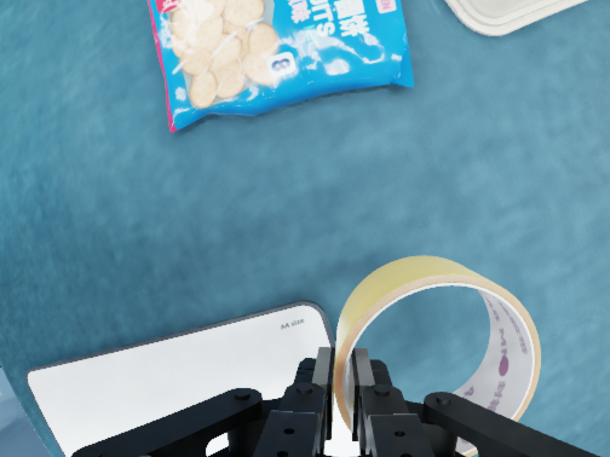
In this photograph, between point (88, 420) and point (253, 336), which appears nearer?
point (253, 336)

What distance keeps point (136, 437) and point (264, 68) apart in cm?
20.4

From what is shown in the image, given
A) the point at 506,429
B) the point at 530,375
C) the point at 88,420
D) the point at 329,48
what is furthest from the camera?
the point at 88,420

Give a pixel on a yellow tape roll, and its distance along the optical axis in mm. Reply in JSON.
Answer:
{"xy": [512, 395], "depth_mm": 139}

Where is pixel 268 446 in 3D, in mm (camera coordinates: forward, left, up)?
(71, 9, -45)

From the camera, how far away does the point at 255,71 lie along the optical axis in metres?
0.221

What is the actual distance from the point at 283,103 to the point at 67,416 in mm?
322

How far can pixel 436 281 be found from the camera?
0.429ft

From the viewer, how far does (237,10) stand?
0.215 meters

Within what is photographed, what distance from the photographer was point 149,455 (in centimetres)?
7.3

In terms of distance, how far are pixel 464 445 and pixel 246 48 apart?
244mm

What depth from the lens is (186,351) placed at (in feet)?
0.844

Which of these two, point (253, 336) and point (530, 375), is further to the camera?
point (253, 336)

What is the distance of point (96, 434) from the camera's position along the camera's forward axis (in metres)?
0.274

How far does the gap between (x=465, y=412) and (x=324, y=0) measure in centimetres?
22.9

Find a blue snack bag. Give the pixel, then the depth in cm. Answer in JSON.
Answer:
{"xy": [228, 23], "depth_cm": 21.7}

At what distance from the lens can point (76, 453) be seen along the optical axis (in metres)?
0.068

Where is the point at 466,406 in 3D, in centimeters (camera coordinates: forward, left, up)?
(9.3, -4.5, -5.0)

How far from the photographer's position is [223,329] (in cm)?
25.3
